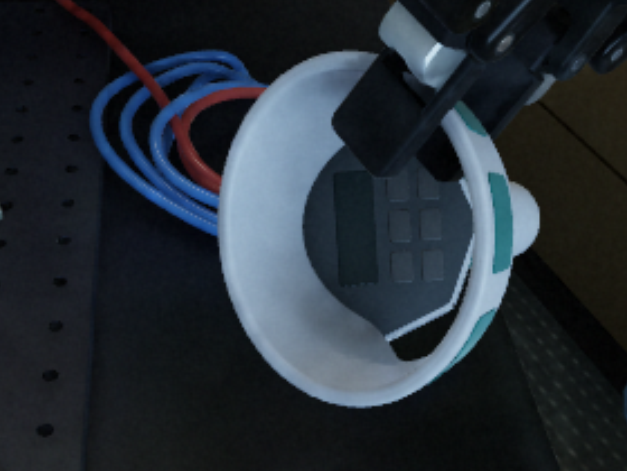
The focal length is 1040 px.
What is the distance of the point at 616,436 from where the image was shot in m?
1.25

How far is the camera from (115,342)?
404 millimetres

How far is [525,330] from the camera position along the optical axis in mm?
1391

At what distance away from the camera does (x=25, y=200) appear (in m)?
0.45

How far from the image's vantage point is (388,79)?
242mm

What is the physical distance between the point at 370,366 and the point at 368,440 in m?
0.09

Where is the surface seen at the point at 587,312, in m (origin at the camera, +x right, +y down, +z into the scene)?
(0.358, 0.101, 1.332)

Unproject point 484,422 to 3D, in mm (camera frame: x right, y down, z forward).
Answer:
(63, 69, 377)

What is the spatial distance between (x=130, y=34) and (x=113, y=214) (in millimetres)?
165

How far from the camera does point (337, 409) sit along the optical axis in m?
0.38

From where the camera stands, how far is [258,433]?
37.0cm

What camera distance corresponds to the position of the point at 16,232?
43.5 cm
